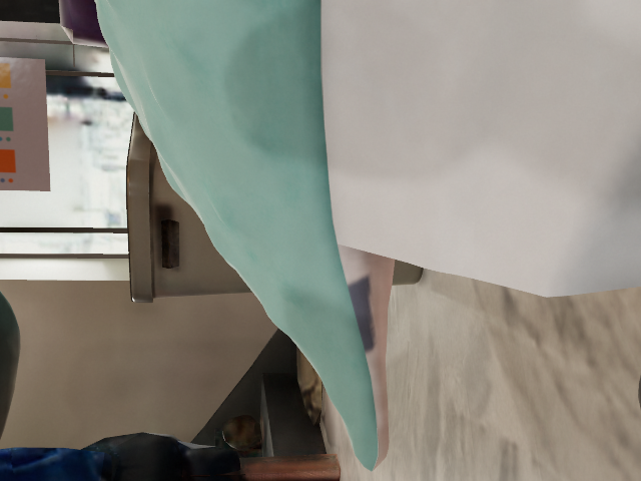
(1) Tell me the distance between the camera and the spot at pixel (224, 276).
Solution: 1.564 m.
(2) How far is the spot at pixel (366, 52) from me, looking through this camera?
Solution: 0.123 m.
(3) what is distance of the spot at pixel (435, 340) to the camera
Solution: 1.552 m.
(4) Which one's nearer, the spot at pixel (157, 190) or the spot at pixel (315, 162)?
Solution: The spot at pixel (315, 162).
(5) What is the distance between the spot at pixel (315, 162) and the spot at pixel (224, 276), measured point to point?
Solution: 1.440 m.
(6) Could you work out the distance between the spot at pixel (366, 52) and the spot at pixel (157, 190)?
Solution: 1.365 m.
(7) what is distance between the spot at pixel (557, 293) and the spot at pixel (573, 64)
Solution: 0.032 m.
